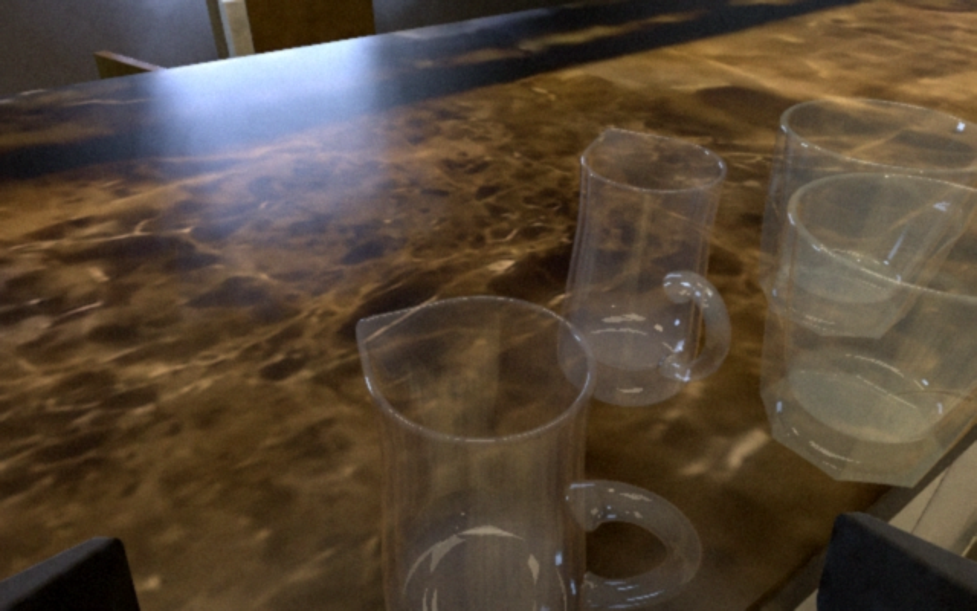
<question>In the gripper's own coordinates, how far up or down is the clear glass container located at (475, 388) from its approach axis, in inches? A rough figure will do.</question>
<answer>Down: 1 in.</answer>
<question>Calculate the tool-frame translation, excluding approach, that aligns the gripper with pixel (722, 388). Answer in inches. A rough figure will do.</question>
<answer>Right: 4 in; down: 3 in.</answer>
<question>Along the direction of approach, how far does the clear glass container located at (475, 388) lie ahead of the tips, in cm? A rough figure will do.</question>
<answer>9 cm.</answer>
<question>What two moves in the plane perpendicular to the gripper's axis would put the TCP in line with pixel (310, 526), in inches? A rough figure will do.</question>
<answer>Left: 2 in; down: 3 in.</answer>
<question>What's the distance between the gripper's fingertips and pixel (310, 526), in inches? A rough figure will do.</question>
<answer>6 in.</answer>
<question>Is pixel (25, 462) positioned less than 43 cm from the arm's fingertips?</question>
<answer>Yes.</answer>
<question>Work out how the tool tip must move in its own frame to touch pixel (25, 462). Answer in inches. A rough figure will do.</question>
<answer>Left: 6 in; down: 3 in; forward: 5 in.</answer>
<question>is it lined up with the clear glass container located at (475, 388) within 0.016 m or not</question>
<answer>No.</answer>
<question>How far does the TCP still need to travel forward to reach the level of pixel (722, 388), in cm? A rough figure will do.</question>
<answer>17 cm.</answer>
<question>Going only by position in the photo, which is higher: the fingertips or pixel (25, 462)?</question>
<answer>Pixel (25, 462).</answer>
